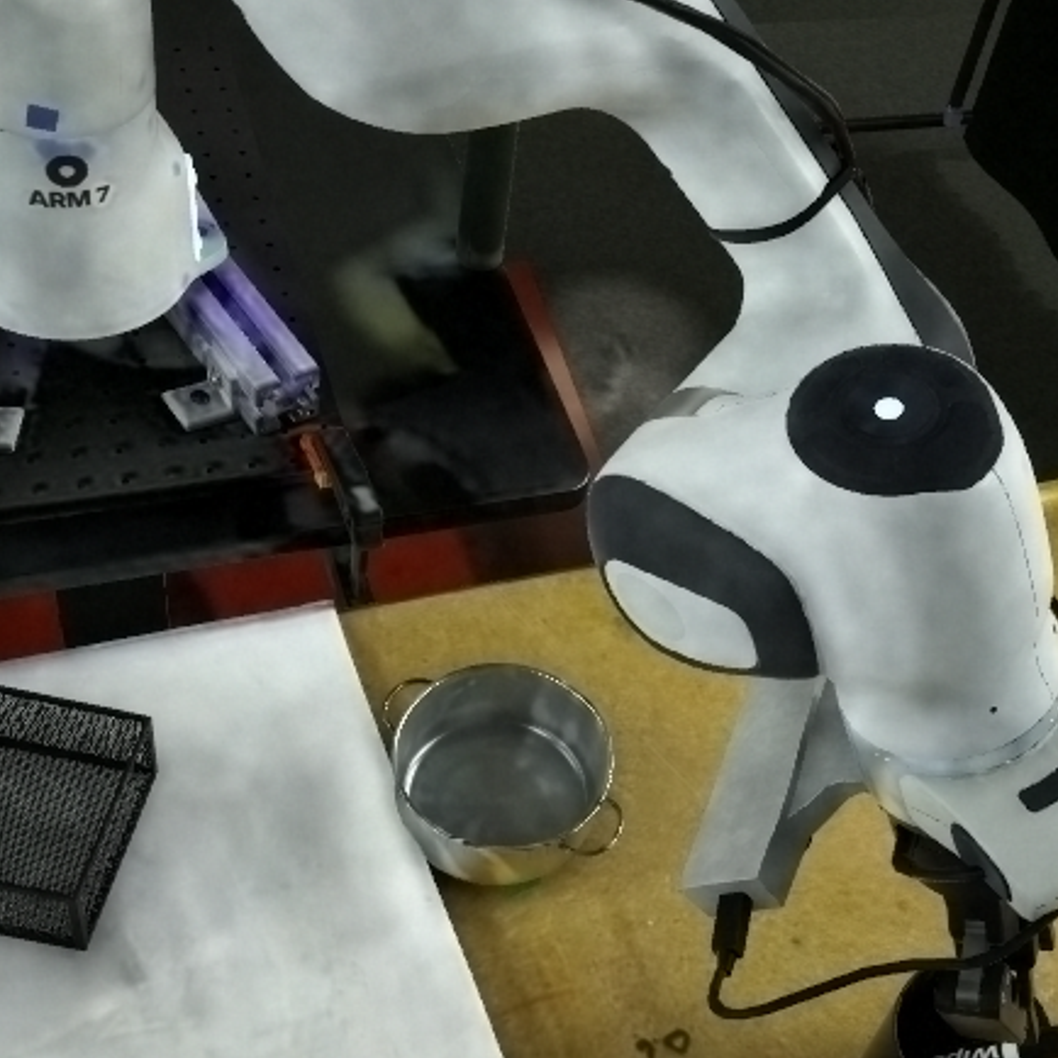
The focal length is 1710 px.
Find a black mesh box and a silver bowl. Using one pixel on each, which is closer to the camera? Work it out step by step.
Black mesh box: pixel (76, 925), depth ≈ 84.9 cm
Silver bowl: pixel (486, 783), depth ≈ 98.3 cm
Comparison: 84.9 < 98.3
Answer: black mesh box
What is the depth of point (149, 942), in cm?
88.2
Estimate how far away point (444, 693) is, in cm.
97.1
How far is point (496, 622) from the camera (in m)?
1.058
